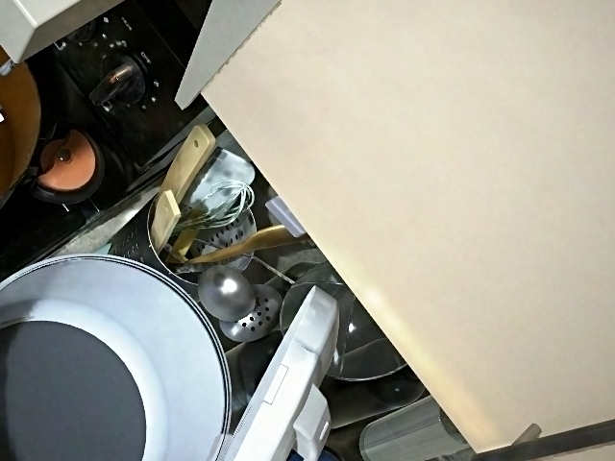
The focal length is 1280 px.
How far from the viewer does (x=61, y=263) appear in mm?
1208

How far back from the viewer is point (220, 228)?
53.97 inches

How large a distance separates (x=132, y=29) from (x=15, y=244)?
0.297 meters

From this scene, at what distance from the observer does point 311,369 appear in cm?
94.9

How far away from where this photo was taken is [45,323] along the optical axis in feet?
4.452

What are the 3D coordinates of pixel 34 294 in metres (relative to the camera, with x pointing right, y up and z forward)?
(-0.282, -0.066, 1.322)

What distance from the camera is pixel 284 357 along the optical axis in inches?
37.13

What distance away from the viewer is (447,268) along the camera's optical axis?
0.754 meters

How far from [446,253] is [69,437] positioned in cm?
70.2

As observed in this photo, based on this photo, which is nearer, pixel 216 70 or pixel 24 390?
pixel 216 70

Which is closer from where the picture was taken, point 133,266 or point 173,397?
point 133,266

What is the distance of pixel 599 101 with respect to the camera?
0.593 m

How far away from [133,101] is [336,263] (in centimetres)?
41.6

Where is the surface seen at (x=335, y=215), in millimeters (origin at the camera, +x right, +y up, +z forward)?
(18, 9, 808)

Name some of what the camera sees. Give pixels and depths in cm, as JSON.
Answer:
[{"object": "steel skimmer", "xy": [275, 305], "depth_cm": 126.1}, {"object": "wooden utensil", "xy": [165, 225], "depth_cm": 117.7}, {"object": "whisk", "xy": [245, 185], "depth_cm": 126.7}, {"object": "steel ladle", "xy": [232, 300], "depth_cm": 122.4}]

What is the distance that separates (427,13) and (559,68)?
0.080 meters

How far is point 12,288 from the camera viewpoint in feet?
4.082

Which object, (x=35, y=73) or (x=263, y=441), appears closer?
(x=263, y=441)
